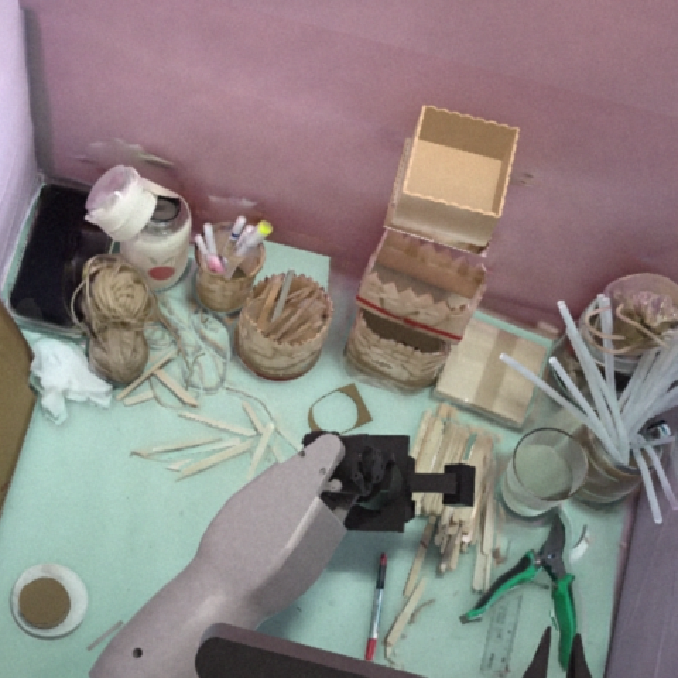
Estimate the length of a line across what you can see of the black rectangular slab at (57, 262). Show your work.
Actual size ≈ 17.4 cm
Edges: (40, 326), (77, 189)
Apparent size = √((77 − 40)² + (326 − 189)²) = 142 px
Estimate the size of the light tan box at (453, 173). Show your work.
Actual size ≈ 12.8 cm
Edges: (436, 242), (468, 115)
Apparent size = √((468 − 436)² + (242 − 115)²) = 131 px
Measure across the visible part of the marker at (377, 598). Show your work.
Actual size ≈ 8.9 cm
Edges: (373, 632), (384, 553)
Apparent size = √((384 − 373)² + (632 − 553)²) = 80 px
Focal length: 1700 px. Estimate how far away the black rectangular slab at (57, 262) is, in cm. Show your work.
Distance = focal length × actual size ÷ apparent size = 1700 × 17.4 ÷ 142 = 208.3 cm
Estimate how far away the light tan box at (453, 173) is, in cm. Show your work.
Distance = focal length × actual size ÷ apparent size = 1700 × 12.8 ÷ 131 = 166.1 cm
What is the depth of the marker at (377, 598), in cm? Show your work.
Distance = focal length × actual size ÷ apparent size = 1700 × 8.9 ÷ 80 = 189.1 cm
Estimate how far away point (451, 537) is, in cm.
190.5
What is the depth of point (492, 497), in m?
1.924
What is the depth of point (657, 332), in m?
1.723
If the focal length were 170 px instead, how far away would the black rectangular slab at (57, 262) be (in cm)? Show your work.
Distance = focal length × actual size ÷ apparent size = 170 × 17.4 ÷ 142 = 20.8 cm
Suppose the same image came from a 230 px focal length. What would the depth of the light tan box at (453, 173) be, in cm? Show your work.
Distance = focal length × actual size ÷ apparent size = 230 × 12.8 ÷ 131 = 22.5 cm
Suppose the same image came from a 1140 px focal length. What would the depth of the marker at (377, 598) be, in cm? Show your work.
Distance = focal length × actual size ÷ apparent size = 1140 × 8.9 ÷ 80 = 126.8 cm
